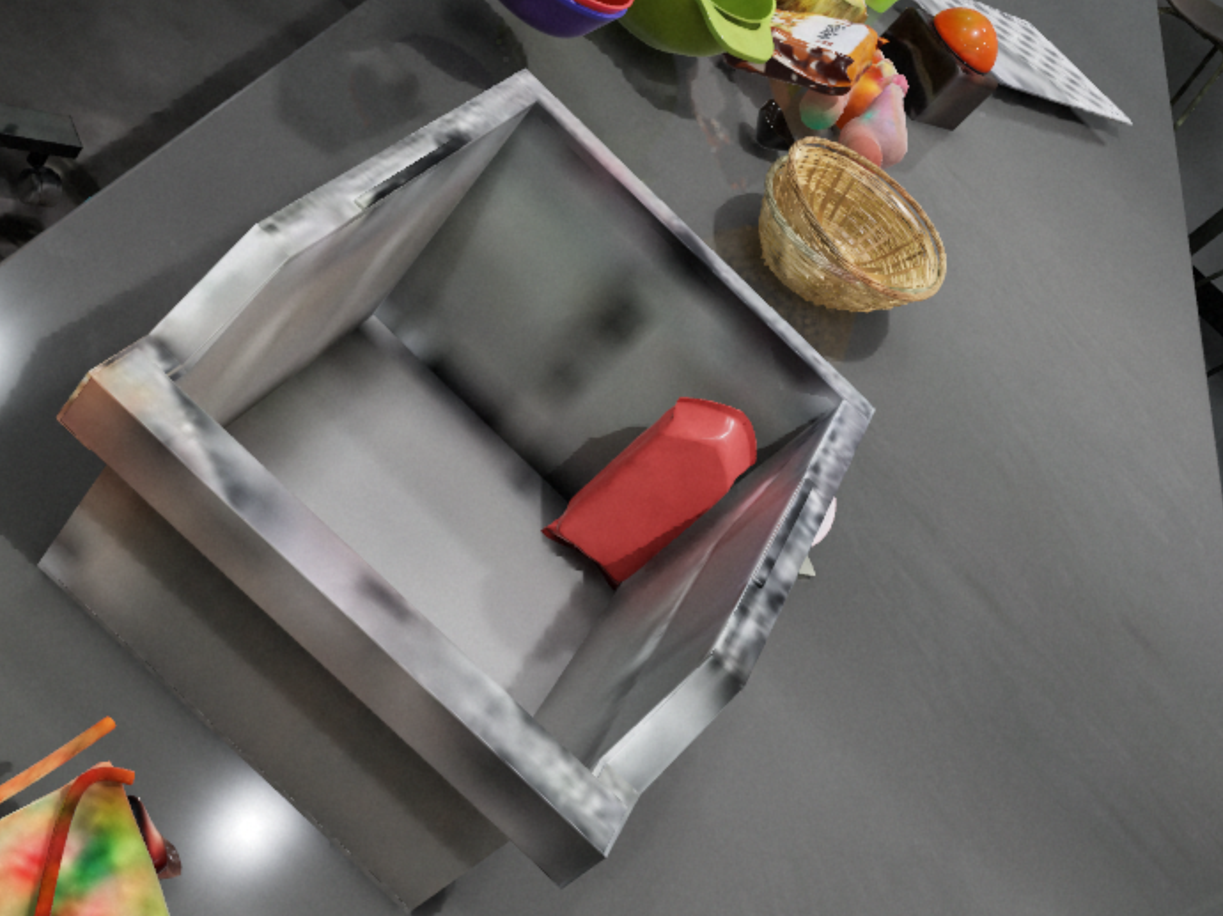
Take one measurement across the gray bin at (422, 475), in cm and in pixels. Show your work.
True span ≈ 27.2 cm
Edges: (221, 258), (704, 728)
Span in the image = √((704 − 221)² + (728 − 258)²) = 674 px
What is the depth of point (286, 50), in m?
2.847
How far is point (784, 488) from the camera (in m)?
0.791
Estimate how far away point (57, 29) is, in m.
2.466
